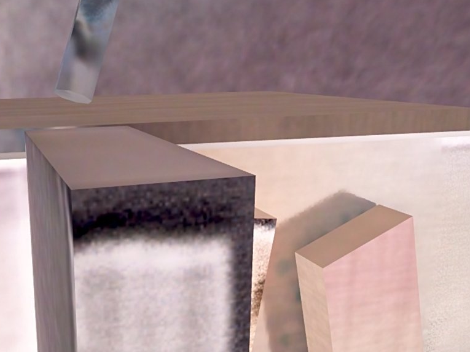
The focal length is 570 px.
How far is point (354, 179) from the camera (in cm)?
25.7
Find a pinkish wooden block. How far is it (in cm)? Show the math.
Pixel: (348, 278)
Endpoints: (306, 331), (420, 316)
Span in the image = sqrt((420 - 306)**2 + (331 - 316)**2) = 115 px
True span ~ 5.1 cm
Depth = focal length * true span / span in the image = 570 * 5.1 / 115 = 25.3 cm
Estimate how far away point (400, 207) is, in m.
0.269
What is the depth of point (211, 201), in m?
0.117
